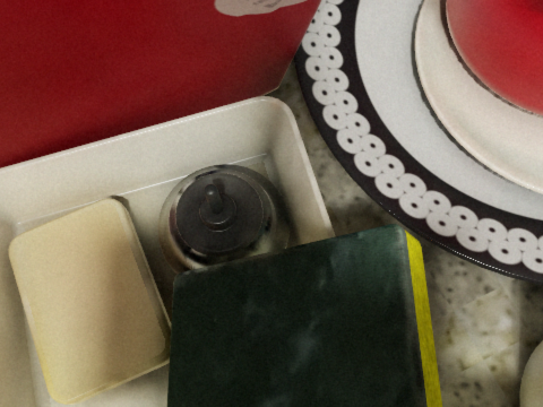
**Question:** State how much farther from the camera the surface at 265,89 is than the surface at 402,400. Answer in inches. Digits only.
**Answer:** 4.7

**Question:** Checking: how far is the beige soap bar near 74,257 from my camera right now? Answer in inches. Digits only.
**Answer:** 10.4

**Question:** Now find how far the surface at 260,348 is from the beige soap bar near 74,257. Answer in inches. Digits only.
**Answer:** 4.1

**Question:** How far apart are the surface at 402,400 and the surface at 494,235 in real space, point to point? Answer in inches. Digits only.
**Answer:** 4.1

